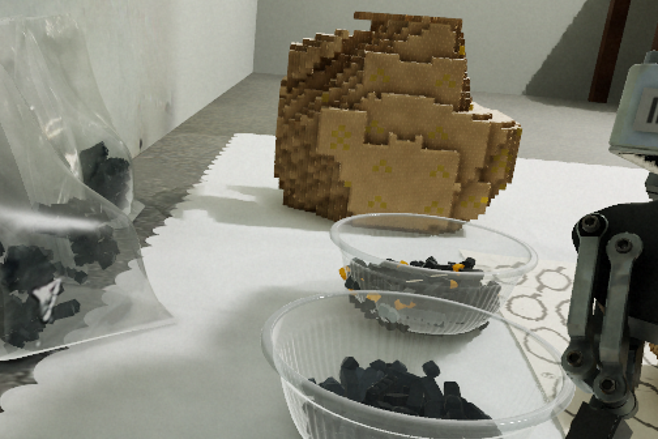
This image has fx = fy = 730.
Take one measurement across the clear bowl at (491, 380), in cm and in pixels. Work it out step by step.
Real size ≈ 11.8 cm
Opposite edges: (264, 355), (538, 424)
Size in the image = √((538 - 264)² + (424 - 355)²) = 283 px
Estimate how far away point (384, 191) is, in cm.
73.4
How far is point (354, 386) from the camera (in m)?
0.391
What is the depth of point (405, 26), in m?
0.707
